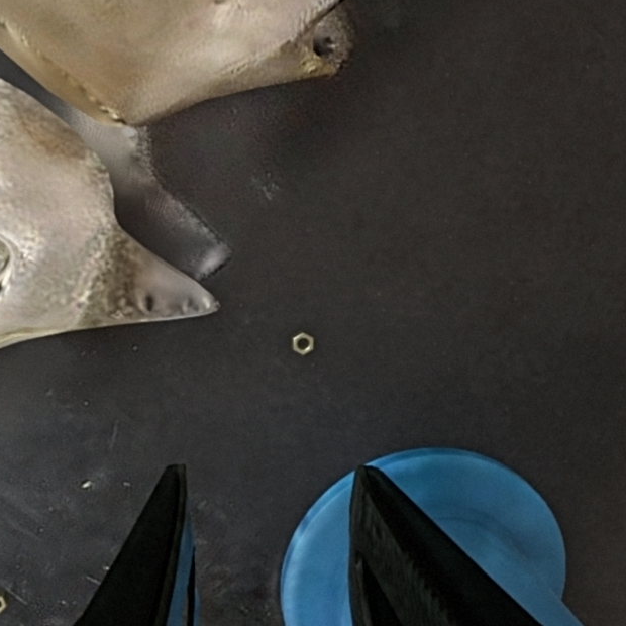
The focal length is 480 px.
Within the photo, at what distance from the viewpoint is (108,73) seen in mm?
116

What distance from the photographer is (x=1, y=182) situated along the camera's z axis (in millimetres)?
102

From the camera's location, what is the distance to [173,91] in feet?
0.434

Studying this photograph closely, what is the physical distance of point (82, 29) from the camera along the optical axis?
108 mm

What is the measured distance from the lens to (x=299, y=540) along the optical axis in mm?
218

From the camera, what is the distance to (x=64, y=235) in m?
0.117

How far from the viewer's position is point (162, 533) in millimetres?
66

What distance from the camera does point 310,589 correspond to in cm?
22.4

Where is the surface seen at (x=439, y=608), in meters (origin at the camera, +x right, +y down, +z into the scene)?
(0.012, 0.030, 0.061)

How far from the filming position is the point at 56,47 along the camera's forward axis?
0.372 ft
